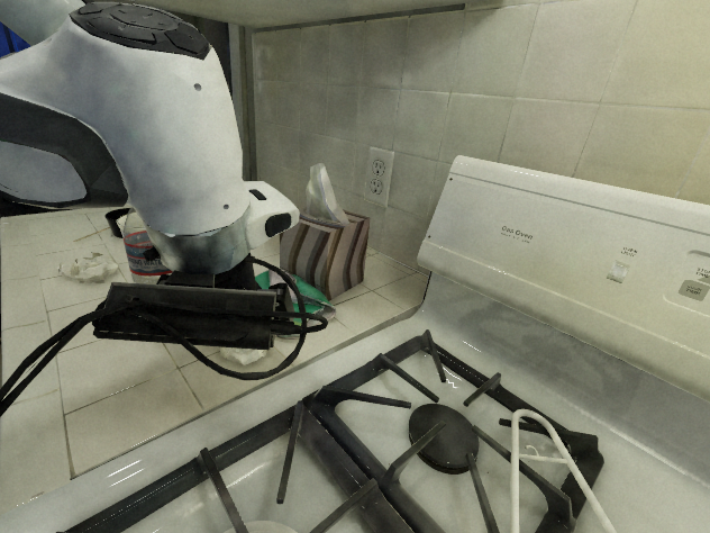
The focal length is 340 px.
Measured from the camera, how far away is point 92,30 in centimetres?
17.9

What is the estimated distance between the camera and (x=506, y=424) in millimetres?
369

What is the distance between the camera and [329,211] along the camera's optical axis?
0.561m

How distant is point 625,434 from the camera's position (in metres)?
0.399

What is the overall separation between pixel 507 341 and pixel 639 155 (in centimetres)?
28.4

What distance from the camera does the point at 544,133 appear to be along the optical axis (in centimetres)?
48.1

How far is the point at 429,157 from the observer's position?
628 millimetres

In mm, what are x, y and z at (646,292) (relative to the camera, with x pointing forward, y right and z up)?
(338, 288, -26)

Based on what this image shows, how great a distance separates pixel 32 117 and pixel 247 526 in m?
0.335

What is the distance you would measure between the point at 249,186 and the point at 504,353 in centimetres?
41.5

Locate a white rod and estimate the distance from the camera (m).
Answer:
(513, 448), 0.333 m

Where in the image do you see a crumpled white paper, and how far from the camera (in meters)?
(99, 265), 0.578 meters

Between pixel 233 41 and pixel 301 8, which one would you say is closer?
pixel 301 8

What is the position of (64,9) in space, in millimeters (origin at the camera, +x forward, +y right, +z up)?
(264, -223, 197)

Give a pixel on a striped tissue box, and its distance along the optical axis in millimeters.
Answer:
(343, 263), 577 millimeters

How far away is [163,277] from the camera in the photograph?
375 mm

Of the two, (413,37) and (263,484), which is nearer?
(263,484)

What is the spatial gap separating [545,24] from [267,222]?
1.480 ft

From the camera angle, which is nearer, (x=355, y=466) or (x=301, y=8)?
(x=355, y=466)

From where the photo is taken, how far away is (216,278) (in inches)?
12.20

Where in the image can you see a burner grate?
[147, 503]
